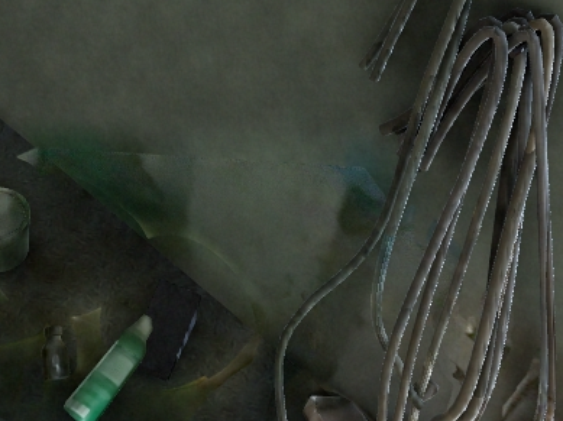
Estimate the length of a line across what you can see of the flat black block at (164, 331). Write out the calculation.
Actual size ≈ 8.7 cm
Edges: (148, 373), (182, 287)
Size in the image = √((182 − 148)² + (373 − 287)²) = 92 px
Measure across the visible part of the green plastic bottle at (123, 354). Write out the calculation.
Actual size ≈ 11.1 cm
Edges: (75, 419), (151, 318)
Size in the image = √((151 − 75)² + (419 − 318)²) = 126 px
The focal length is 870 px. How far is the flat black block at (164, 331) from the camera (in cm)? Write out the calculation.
Depth = focal length × actual size / size in the image = 870 × 8.7 / 92 = 82.3 cm
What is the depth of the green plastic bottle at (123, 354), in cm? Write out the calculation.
Depth = focal length × actual size / size in the image = 870 × 11.1 / 126 = 76.6 cm
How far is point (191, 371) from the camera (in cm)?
84.2
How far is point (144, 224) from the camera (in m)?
0.93
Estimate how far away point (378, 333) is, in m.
0.61
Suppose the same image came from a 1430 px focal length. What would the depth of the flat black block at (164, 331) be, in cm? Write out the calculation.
Depth = focal length × actual size / size in the image = 1430 × 8.7 / 92 = 135.2 cm
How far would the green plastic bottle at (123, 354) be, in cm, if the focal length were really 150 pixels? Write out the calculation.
Depth = focal length × actual size / size in the image = 150 × 11.1 / 126 = 13.2 cm
